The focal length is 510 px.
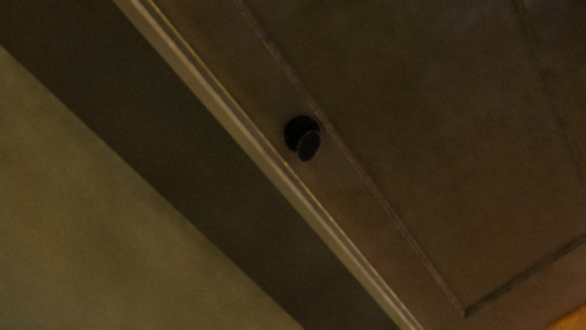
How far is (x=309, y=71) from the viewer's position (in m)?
0.854

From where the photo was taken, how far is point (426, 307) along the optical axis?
1.188m

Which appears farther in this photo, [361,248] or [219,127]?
[361,248]

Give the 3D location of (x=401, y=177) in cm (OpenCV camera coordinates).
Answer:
(21.2, 2.4, 100.3)

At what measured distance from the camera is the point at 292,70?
0.844 m

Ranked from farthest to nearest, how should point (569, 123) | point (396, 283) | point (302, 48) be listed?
1. point (396, 283)
2. point (569, 123)
3. point (302, 48)

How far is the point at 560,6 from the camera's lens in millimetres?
886

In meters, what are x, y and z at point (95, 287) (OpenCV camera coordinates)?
(-0.188, 0.116, 0.487)

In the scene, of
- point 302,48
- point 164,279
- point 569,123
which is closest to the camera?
point 164,279

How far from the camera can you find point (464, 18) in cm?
87.1

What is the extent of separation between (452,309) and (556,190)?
36.1cm

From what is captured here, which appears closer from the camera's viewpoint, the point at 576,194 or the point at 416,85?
the point at 416,85

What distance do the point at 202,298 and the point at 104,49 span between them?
1.142ft

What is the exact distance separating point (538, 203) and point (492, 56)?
1.279 ft

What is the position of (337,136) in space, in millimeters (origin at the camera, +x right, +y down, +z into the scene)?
(79, -50, 919)

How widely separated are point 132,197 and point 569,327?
3.817 feet

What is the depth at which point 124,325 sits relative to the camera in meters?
0.488

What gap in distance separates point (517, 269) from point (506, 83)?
1.636 feet

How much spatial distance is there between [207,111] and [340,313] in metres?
0.498

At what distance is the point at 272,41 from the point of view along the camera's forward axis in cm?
81.5

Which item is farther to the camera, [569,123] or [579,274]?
[579,274]

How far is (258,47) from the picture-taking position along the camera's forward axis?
801 millimetres

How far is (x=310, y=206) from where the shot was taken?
897 mm
